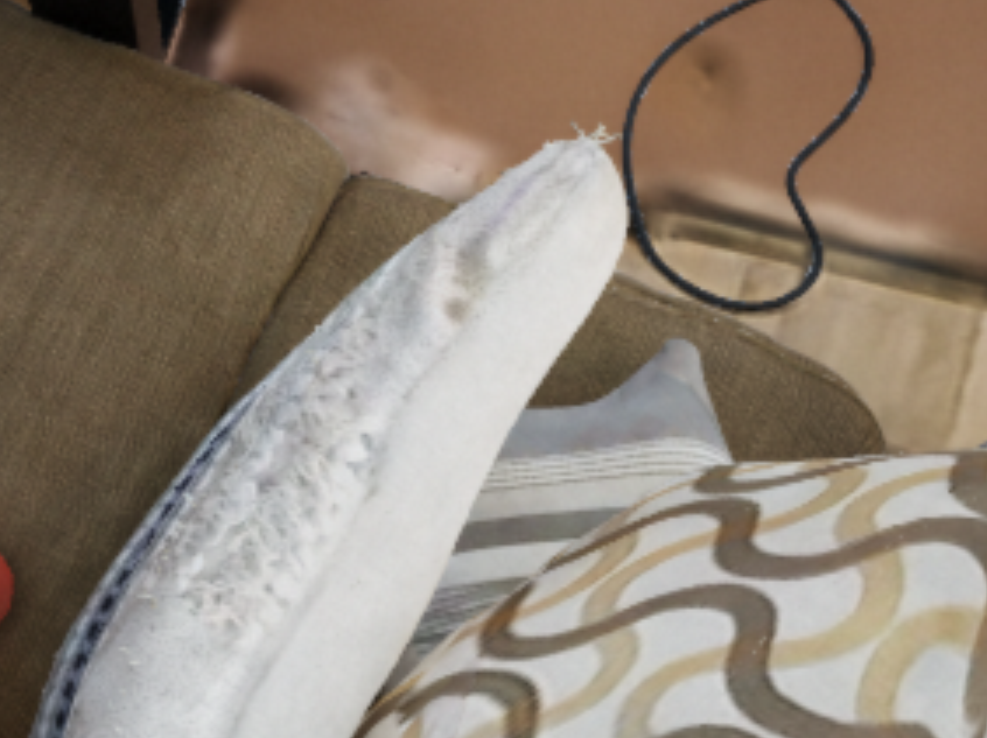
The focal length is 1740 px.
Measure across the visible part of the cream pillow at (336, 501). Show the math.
Physical size ~ 17.4 cm
Edge pixels: (213, 428), (444, 566)
Apparent size = sqrt((444 - 213)**2 + (566 - 428)**2) = 269 px
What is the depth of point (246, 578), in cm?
100.7
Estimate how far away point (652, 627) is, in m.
0.98
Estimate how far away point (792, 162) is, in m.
2.02
